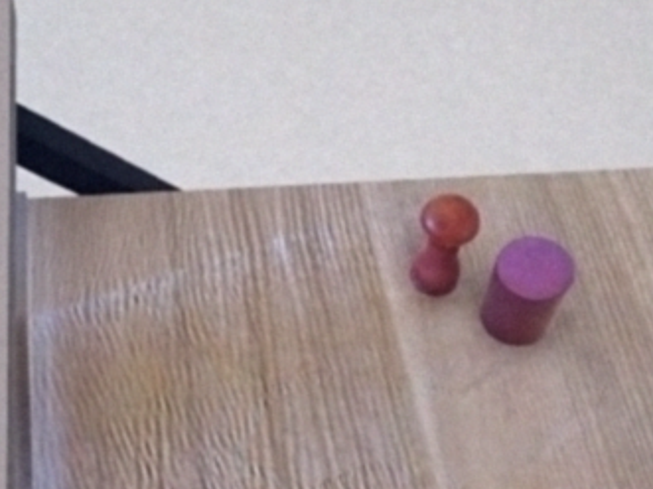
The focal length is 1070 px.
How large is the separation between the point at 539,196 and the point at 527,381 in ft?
0.405

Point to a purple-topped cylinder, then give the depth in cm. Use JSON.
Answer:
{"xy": [531, 279], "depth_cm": 49.9}

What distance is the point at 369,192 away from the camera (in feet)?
1.890

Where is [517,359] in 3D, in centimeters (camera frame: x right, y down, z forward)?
(9.4, 5.6, 51.6)

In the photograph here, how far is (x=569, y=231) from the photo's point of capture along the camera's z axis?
57.3 centimetres

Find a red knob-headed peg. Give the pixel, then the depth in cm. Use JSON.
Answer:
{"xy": [456, 229], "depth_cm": 49.6}

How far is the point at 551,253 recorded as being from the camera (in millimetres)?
511

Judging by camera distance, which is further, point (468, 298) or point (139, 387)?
point (468, 298)

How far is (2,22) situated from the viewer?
1.448ft

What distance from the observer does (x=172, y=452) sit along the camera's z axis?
46.8 cm

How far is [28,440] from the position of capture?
1.508 feet

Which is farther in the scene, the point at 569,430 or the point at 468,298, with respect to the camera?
the point at 468,298

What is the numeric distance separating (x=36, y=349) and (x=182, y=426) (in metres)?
0.078

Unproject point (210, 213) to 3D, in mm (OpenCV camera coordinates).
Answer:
(-60, -16, 556)

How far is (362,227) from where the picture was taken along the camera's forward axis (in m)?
0.560

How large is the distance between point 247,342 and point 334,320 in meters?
0.044

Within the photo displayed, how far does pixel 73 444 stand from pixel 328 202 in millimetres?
186

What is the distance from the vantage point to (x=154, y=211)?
0.553m

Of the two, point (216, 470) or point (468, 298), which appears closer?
point (216, 470)
